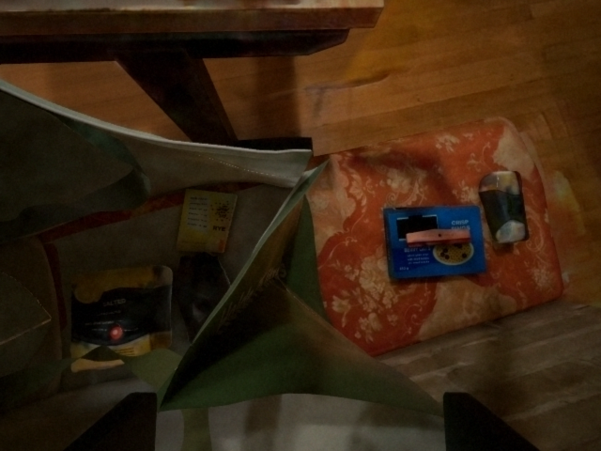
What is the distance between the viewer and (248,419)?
11.01 inches

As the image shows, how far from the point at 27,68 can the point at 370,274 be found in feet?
4.352

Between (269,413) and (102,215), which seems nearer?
(269,413)

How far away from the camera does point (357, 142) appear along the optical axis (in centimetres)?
102.8

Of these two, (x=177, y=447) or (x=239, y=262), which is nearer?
(x=177, y=447)

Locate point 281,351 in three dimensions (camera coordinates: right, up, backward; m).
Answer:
(-0.014, -0.090, -0.193)

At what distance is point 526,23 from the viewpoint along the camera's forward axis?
44.16 inches

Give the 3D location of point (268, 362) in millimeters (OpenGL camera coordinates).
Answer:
(-21, -88, -174)

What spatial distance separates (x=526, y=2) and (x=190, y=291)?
1.676 m

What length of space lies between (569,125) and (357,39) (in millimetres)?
938

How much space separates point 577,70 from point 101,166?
1.716 meters

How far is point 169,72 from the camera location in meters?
0.384

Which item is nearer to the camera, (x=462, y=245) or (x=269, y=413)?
(x=269, y=413)

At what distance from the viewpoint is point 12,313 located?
1.124 ft

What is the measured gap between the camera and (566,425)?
31.4cm

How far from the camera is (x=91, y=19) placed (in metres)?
0.284

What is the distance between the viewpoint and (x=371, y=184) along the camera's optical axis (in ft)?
1.910

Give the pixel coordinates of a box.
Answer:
(427, 217)
